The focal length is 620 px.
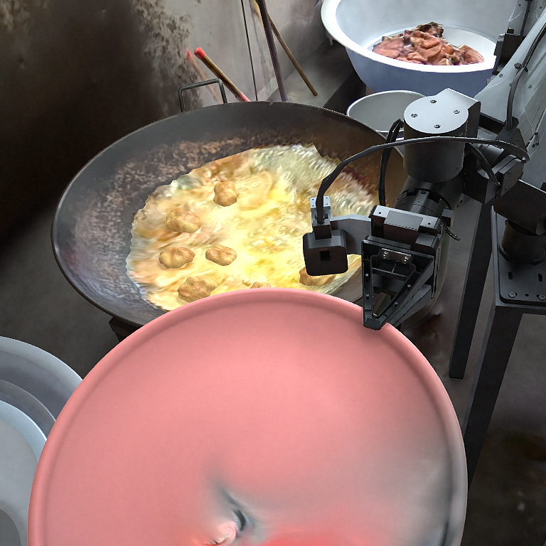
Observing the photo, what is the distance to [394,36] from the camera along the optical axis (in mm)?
2191

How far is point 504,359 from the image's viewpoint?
1.088m

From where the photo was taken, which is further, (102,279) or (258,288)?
(102,279)

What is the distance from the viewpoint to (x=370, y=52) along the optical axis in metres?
1.805

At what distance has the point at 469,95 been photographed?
1.895 m

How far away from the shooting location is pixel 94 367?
545 millimetres

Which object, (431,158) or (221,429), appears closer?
(221,429)

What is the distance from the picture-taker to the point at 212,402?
20.17 inches

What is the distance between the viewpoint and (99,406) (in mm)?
527

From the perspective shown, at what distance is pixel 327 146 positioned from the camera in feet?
4.280

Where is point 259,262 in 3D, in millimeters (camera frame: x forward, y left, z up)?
(1148, 26, 19)

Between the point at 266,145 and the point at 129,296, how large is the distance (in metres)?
0.489

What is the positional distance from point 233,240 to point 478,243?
1.933ft

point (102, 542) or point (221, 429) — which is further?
point (221, 429)

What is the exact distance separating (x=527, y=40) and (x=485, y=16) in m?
1.729

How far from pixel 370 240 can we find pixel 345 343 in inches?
4.03

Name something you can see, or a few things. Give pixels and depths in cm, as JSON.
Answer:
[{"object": "brown wooden stick", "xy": [304, 77], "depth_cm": 202.5}, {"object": "long cylindrical stick", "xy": [239, 97], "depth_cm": 176.6}, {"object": "dark rod", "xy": [274, 50], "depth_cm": 188.0}]

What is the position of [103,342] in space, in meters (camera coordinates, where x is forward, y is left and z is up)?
(1.705, 0.469, -0.192)
